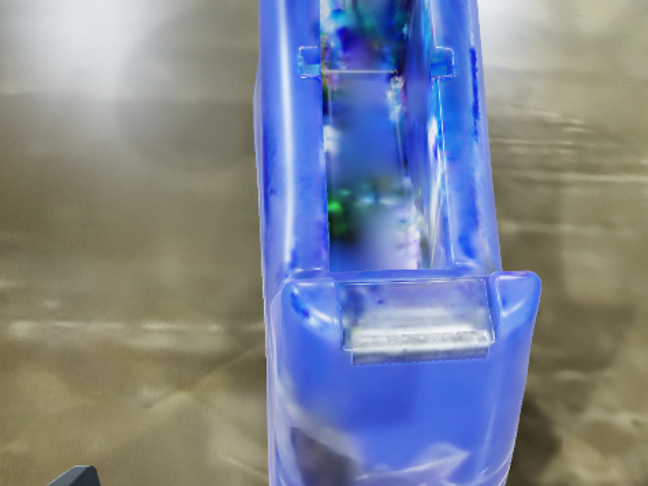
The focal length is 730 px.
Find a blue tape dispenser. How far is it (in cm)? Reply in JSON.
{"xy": [361, 315], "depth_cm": 13.8}
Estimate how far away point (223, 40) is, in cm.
33.9
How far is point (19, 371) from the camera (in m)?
0.227
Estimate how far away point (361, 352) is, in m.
0.133
